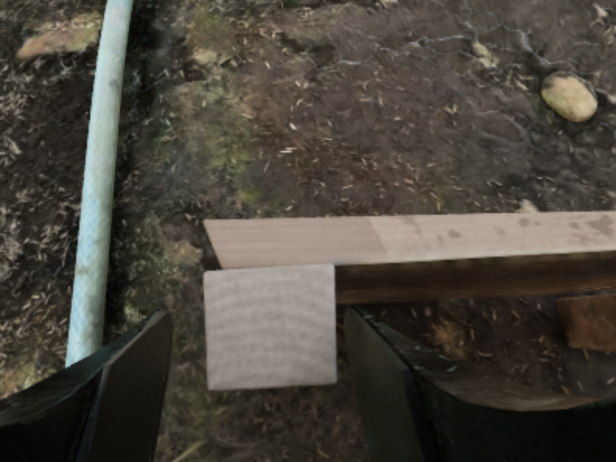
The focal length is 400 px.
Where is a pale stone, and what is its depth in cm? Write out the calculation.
Pixel: (577, 92)
Opposite edges: (545, 79), (594, 111)
Span in the image = sqrt((594 - 545)^2 + (111 - 79)^2) = 59 px
True span: about 5.6 cm
Depth = focal length * true span / span in the image = 400 * 5.6 / 59 = 38.0 cm
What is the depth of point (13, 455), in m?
0.061
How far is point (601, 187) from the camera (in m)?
0.368
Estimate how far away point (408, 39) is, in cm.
44.2
